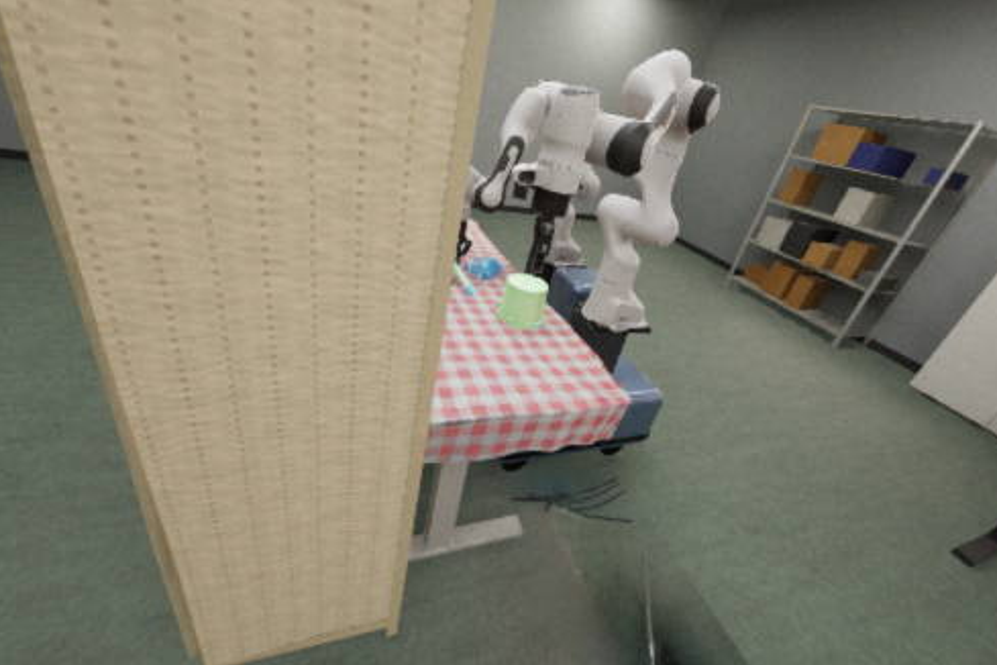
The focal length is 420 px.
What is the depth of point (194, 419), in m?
0.621
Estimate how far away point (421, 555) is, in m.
1.297
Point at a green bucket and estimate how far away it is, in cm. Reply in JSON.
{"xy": [514, 307], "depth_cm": 119.6}
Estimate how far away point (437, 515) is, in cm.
123.9
